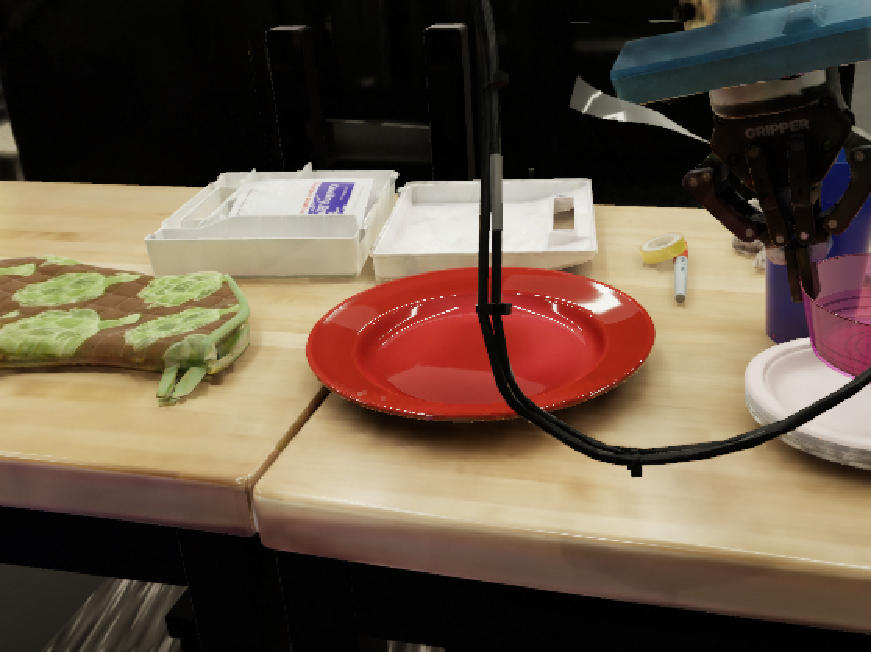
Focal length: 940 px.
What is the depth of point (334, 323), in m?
0.733
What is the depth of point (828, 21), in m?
0.445
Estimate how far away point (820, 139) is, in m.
0.551
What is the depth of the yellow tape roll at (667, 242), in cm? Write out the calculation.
True size ~ 4.2 cm
Opposite edges: (641, 255), (685, 240)
Apparent size = sqrt((685 - 641)**2 + (255 - 240)**2) = 46 px
Distance from the camera = focal length * true size / apparent size = 940 * 4.2 / 46 = 85.8 cm
